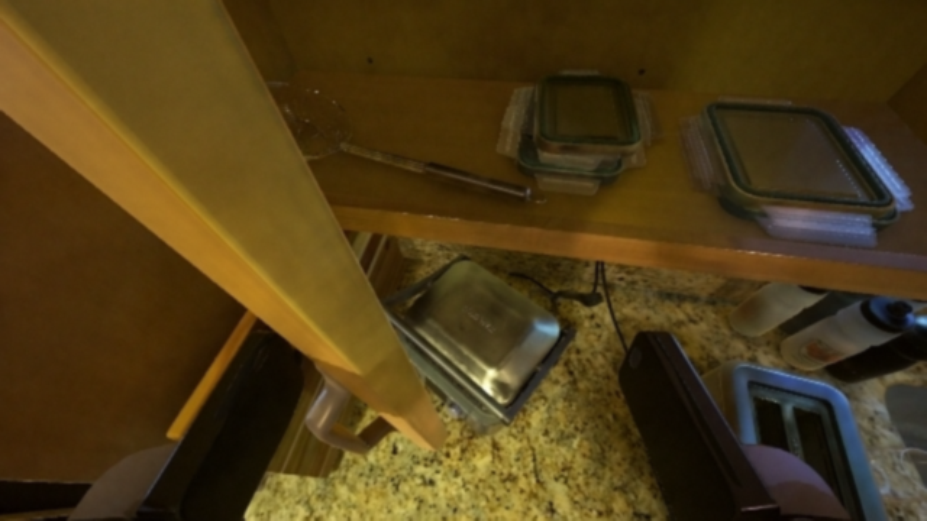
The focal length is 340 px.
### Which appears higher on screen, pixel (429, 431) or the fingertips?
The fingertips are higher in the photo.

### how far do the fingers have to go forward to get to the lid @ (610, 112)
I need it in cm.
Still 34.5 centimetres.

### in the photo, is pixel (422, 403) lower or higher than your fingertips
In the photo, pixel (422, 403) appears lower than the fingertips.

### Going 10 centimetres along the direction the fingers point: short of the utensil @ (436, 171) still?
Yes.

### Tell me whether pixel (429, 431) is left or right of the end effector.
Left, I think.

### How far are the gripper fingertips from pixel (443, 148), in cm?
About 36.9 centimetres.

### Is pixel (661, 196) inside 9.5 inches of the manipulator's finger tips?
No.

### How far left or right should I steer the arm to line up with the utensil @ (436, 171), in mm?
30 millimetres left, approximately.

